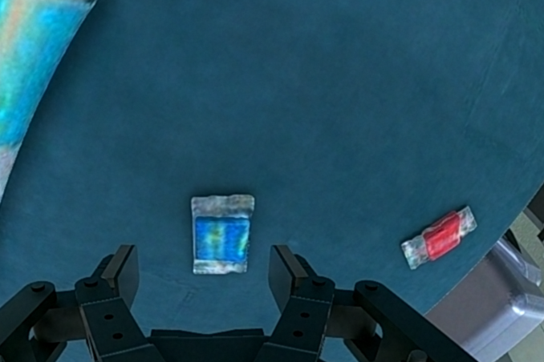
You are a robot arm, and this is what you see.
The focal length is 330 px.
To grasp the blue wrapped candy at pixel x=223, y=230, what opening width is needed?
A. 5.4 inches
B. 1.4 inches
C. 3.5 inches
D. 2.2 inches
B
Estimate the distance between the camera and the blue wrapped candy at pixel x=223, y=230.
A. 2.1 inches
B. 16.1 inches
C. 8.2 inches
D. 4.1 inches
C
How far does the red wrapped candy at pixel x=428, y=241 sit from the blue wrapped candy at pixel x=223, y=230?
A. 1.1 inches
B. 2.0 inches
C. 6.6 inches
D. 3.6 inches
C
